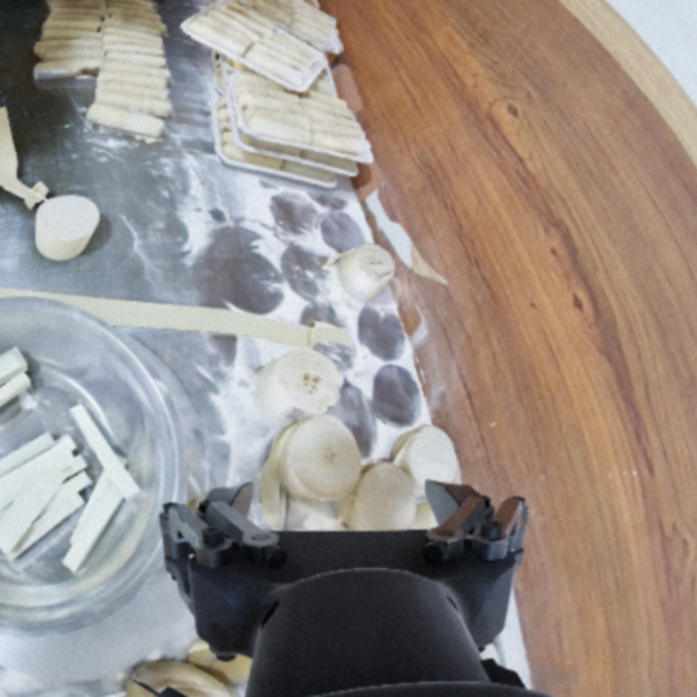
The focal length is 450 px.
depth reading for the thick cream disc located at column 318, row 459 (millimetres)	419
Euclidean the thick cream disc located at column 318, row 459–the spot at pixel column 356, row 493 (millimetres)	55
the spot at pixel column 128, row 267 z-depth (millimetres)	414
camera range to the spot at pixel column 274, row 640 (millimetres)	70
